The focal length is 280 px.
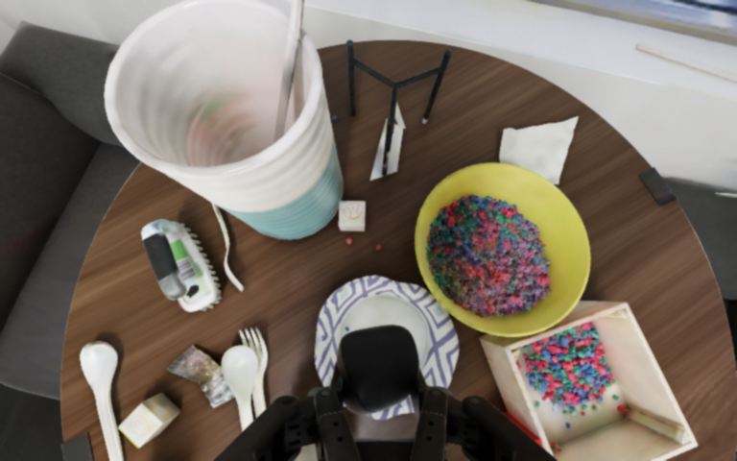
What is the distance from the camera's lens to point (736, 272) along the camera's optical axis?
32.45 inches

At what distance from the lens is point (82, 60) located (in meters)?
0.942

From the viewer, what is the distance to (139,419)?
10.82 inches

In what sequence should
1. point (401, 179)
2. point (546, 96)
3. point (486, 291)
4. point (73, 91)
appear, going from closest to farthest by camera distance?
point (486, 291), point (401, 179), point (546, 96), point (73, 91)

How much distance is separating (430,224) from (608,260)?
23.3 centimetres

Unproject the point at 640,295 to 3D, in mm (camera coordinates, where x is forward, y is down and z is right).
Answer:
(340, 78, 328)

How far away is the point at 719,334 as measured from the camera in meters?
0.332

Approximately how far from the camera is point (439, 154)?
37.6cm

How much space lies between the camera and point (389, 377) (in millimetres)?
163

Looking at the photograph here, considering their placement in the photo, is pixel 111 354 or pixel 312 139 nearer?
pixel 312 139

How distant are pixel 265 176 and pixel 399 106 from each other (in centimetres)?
27.7

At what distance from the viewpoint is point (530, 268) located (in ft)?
1.014

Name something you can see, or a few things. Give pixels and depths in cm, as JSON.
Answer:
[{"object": "plastic utensil", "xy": [260, 393], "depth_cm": 29.9}, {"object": "white spoon", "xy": [100, 374], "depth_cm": 30.7}, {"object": "colorful granules", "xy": [461, 248], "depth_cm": 32.4}, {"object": "white scrub brush", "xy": [193, 292], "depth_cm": 30.4}, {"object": "yellow bowl", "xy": [545, 197], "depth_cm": 30.6}, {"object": "wooden box", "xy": [655, 424], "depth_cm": 27.6}]

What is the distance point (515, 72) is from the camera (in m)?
0.406

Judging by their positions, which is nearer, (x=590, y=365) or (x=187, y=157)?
(x=187, y=157)

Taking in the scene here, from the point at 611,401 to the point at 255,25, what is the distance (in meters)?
0.492

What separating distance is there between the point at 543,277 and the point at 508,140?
17.4 centimetres

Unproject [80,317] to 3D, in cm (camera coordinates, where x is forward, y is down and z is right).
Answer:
(32.3, 9.9, -33.0)
